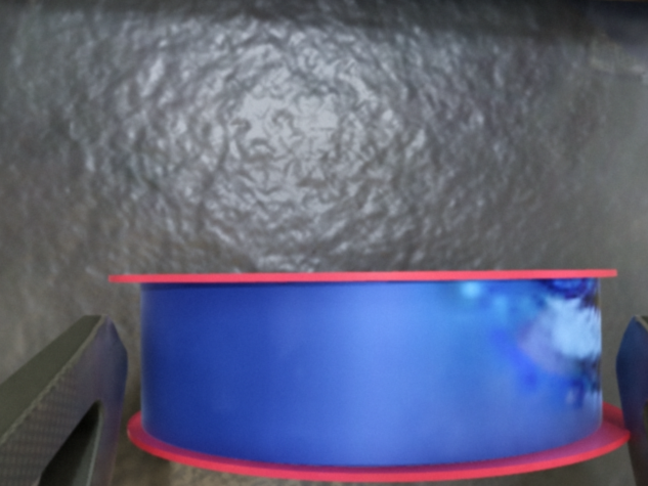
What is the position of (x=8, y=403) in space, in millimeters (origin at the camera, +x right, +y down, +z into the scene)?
(-42, 21, 100)

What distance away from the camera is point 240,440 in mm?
112

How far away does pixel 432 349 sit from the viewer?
0.351 feet

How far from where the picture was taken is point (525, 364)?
0.112m

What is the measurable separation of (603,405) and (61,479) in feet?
0.340

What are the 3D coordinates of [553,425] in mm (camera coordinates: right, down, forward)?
(36, 28, 115)

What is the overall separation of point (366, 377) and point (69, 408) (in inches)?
1.71

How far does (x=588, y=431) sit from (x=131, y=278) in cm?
7.9

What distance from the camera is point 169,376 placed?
0.402 ft

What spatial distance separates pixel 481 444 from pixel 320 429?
0.93 inches

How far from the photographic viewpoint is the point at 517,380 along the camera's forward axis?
4.37 inches

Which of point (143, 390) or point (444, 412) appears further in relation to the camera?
point (143, 390)

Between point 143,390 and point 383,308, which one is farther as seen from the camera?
point 143,390

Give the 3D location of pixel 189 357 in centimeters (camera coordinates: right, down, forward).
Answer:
(-2.1, 1.8, 11.8)

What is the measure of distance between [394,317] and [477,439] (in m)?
0.022

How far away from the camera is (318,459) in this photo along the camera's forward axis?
107mm

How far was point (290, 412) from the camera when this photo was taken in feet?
0.356

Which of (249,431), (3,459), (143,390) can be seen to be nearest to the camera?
(3,459)

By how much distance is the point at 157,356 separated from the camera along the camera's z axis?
126 millimetres

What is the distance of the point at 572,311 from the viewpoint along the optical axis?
11.9cm

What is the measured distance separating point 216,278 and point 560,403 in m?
0.057

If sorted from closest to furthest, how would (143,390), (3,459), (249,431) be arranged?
1. (3,459)
2. (249,431)
3. (143,390)
